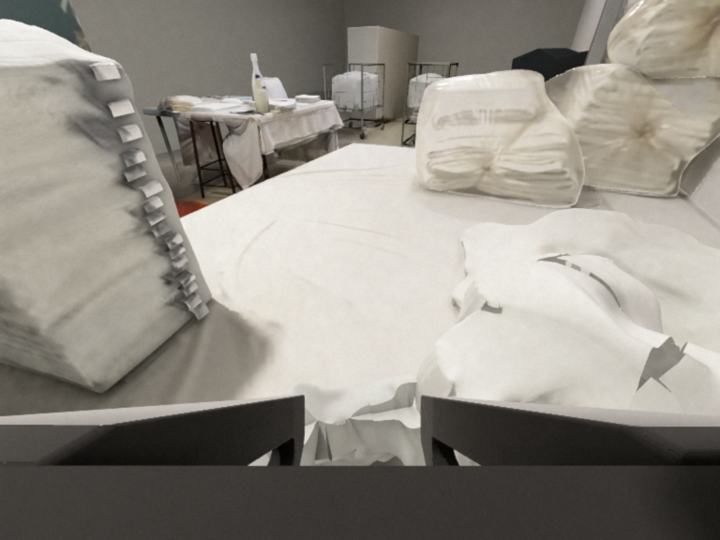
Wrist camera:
Can you tell if point <591, 237> is closer to the camera than point <653, 197>? Answer yes or no.
Answer:
yes
If I'm looking through this camera, how far away is point <75, 186>? Answer in a sentence.
Answer:
Point <75, 186> is at a depth of 327 mm.
Would you say point <93, 280> sits under 700 mm away from the camera? Answer yes or no.
Answer:
yes
I'd like the distance from the camera to point <644, 127>. Answer in a sentence.
Answer:
The distance from the camera to point <644, 127> is 916 mm.
